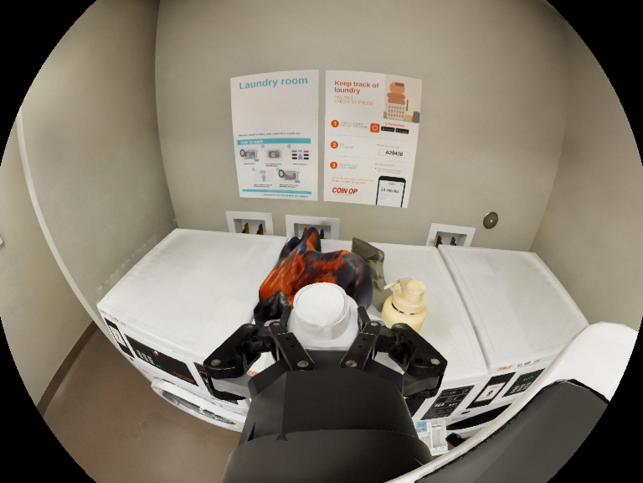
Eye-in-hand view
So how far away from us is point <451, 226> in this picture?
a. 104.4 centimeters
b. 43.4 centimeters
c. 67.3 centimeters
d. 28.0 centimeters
a.
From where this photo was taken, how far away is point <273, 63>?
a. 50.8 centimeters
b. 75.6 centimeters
b.
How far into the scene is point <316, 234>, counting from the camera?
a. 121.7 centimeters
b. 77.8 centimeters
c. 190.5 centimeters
b.
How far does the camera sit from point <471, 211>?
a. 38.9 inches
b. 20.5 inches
a.
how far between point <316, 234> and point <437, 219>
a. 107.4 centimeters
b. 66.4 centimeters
b.
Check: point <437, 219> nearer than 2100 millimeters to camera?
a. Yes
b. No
a.
